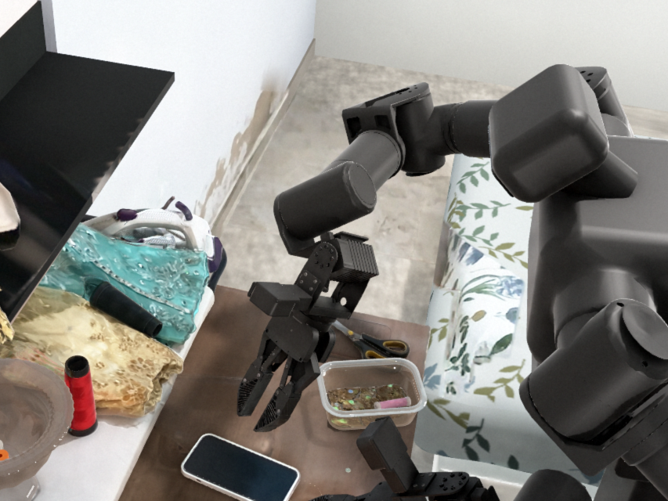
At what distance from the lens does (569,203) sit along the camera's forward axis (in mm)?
1060

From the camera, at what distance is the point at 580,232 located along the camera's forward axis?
1017 millimetres

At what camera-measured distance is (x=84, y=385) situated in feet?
4.321

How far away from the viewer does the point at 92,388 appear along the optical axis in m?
1.338

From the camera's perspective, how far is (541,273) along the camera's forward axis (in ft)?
3.438

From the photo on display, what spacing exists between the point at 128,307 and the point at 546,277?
0.699 metres

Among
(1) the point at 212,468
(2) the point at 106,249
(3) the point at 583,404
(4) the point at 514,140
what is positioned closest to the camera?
(3) the point at 583,404

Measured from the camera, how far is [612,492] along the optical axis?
1.389m

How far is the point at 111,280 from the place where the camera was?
5.097 ft

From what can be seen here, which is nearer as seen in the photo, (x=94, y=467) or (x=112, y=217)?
(x=94, y=467)

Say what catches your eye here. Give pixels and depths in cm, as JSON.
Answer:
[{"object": "white-edged phone", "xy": [232, 466], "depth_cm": 140.1}, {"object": "black thread cone", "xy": [147, 326], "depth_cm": 148.0}, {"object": "clear plastic sequin container", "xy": [376, 375], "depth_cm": 154.5}]

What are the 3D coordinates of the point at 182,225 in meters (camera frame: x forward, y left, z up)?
(1.633, 0.250, 0.042)

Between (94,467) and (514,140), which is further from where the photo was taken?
(94,467)

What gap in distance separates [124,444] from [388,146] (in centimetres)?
56.4

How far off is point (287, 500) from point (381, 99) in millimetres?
602

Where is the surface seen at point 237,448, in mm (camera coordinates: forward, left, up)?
(1427, 139, -286)

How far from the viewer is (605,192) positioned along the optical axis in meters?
1.059

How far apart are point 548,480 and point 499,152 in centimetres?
34.1
